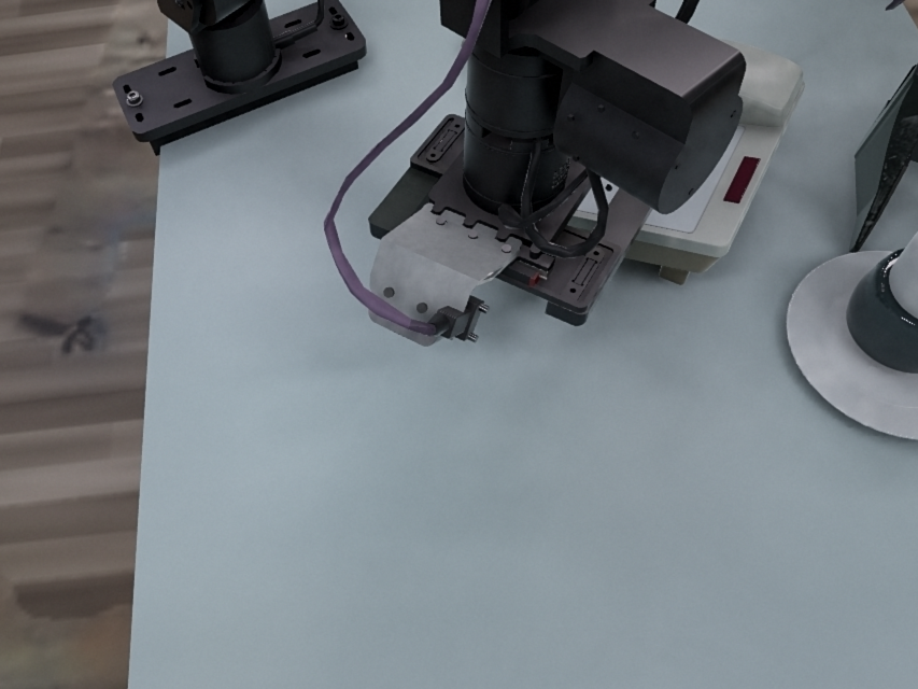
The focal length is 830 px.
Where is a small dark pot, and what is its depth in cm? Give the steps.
Location: (873, 296)
Edge pixels: (870, 270), (902, 372)
Size in pixels = √((902 − 870)² + (372 − 270)²) = 107 px
Physical size ≈ 6.5 cm
Distance = focal length × physical size / size in pixels = 830 × 6.5 / 107 = 50.4 cm
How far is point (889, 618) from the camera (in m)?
0.451
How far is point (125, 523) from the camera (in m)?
1.298
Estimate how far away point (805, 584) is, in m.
0.463
